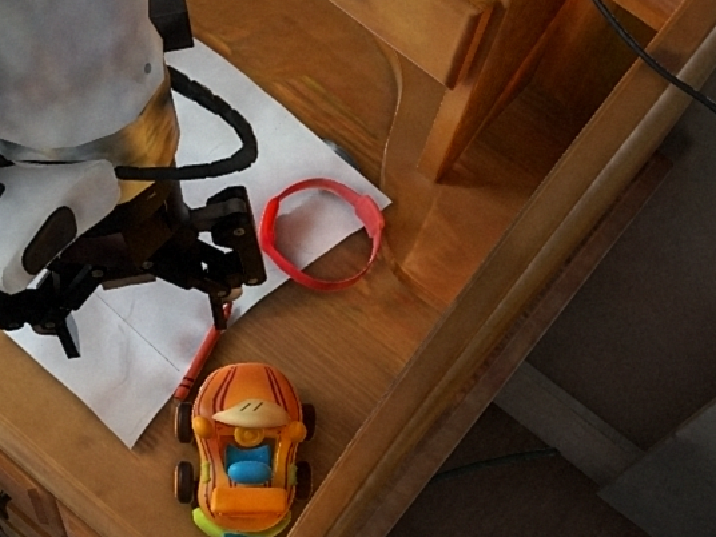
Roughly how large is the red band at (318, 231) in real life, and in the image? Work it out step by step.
Real span ≈ 9.0 cm
Edges: (265, 208), (375, 257)
Span in pixels = √((375 − 265)² + (257 − 208)²) = 120 px
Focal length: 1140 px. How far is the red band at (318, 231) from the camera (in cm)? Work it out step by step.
Depth = focal length × real span ÷ span in pixels = 1140 × 9.0 ÷ 120 = 85.5 cm
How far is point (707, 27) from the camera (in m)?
0.531
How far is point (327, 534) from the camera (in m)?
0.630
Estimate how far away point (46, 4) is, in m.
0.403
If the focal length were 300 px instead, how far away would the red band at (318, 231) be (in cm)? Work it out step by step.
Depth = focal length × real span ÷ span in pixels = 300 × 9.0 ÷ 120 = 22.5 cm
